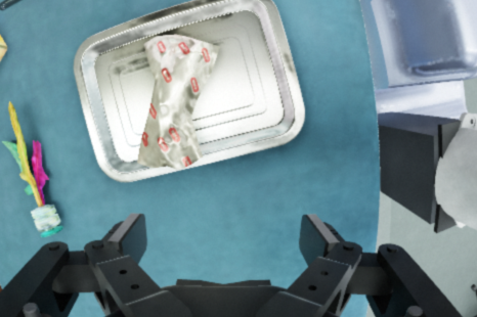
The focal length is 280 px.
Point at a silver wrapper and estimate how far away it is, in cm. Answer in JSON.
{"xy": [180, 147], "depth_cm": 28.8}
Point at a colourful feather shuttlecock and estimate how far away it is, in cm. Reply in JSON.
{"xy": [41, 213], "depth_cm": 31.3}
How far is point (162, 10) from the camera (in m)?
0.277
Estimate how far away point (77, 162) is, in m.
0.334
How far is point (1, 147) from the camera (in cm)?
33.9
